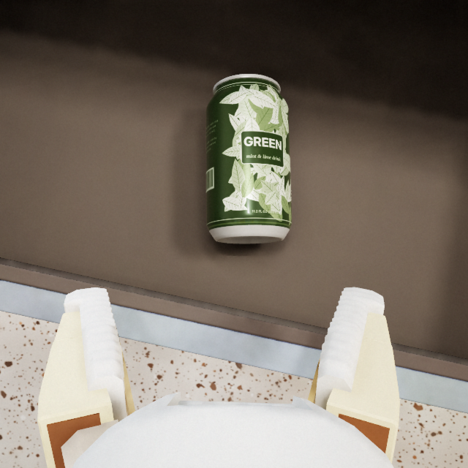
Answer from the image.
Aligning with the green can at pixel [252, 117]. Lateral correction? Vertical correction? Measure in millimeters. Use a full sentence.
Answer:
Pointing the fingers straight at the green can calls for a shift of 18 mm to the right and 66 mm up.
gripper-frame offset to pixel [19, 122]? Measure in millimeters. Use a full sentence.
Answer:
Relative to the jaws and in their own frame, pixel [19, 122] is 184 mm to the left, 53 mm up and 203 mm forward.
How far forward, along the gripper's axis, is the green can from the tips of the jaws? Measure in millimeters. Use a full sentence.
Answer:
The green can lies ahead of the gripper tips, along the gripper axis, by 136 mm.
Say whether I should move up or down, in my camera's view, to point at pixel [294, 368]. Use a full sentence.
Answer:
To point right at pixel [294, 368], the image-frame shift for the gripper is down.
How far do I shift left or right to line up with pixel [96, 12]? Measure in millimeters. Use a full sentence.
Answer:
To line the gripper up with pixel [96, 12], it needs to move 121 mm to the left.
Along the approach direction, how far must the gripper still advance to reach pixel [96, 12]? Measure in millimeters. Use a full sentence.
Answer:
In the pointing direction, the distance still to close between the jaws and pixel [96, 12] is 256 mm.
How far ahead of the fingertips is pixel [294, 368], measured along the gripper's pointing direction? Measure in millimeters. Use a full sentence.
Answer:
Ignoring sideways offset, pixel [294, 368] is ahead of the fingertips along the tool axis by 23 mm.
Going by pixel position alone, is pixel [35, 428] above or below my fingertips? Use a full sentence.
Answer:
In the 2D image, pixel [35, 428] is below the fingertips.
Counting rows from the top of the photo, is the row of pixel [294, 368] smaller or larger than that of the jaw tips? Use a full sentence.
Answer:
The row number is larger for pixel [294, 368].
